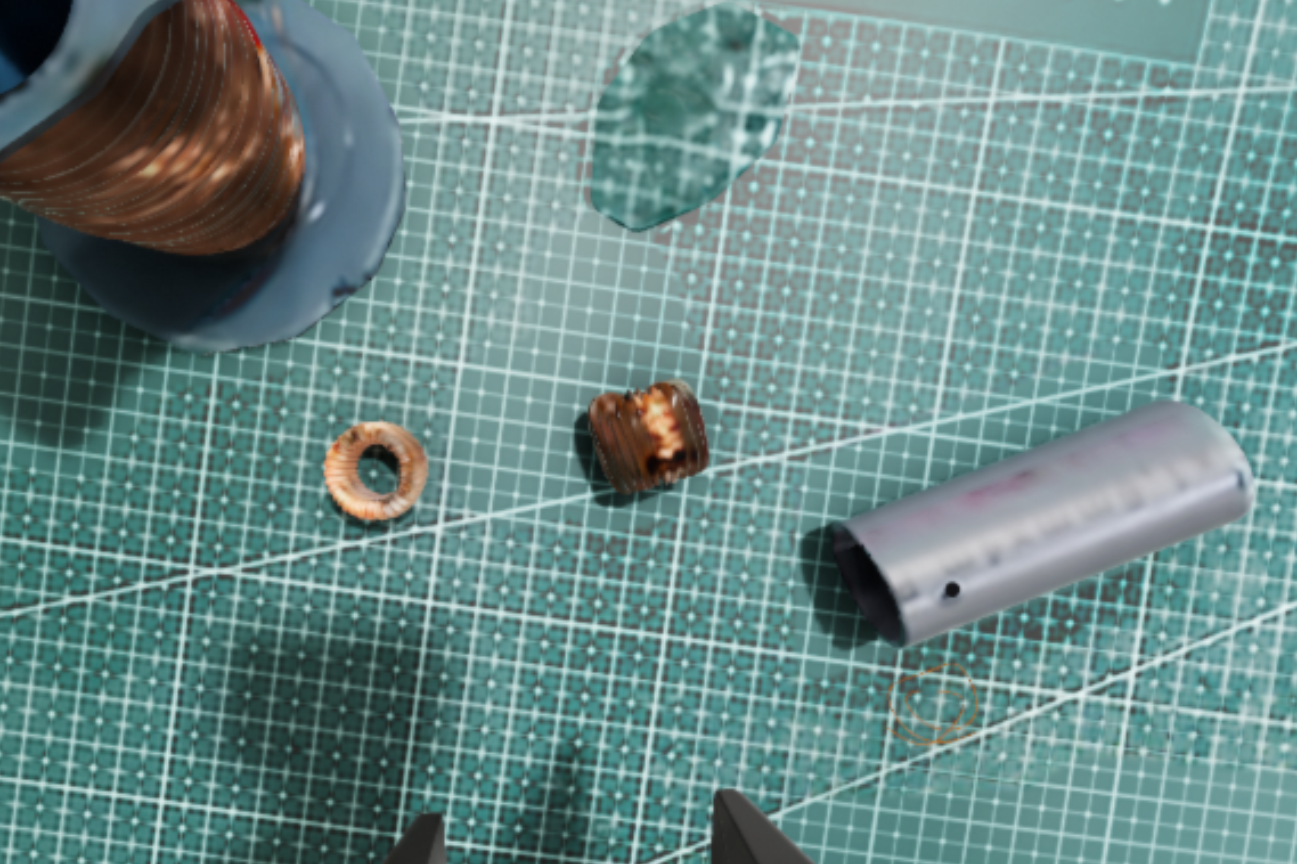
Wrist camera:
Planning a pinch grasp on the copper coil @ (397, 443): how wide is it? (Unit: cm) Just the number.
1.9
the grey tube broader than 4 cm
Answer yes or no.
No.
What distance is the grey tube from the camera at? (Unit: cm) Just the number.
14.1
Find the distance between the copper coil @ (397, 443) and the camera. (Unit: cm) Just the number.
15.0
